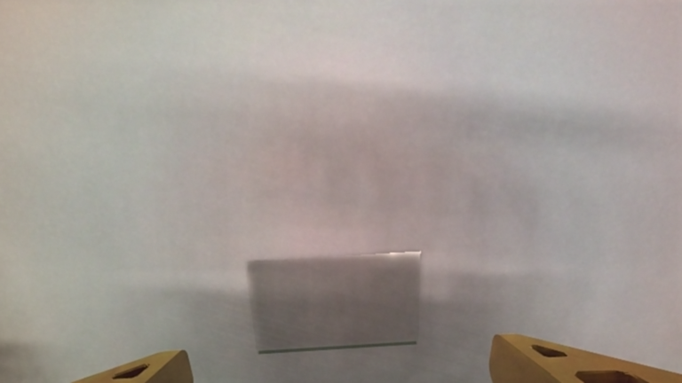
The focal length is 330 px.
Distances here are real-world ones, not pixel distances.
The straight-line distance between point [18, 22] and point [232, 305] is 4.1 inches.
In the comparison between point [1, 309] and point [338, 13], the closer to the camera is point [338, 13].
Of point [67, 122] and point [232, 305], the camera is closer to point [67, 122].
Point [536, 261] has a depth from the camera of 4.7 inches.
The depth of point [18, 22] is 3.6 inches.
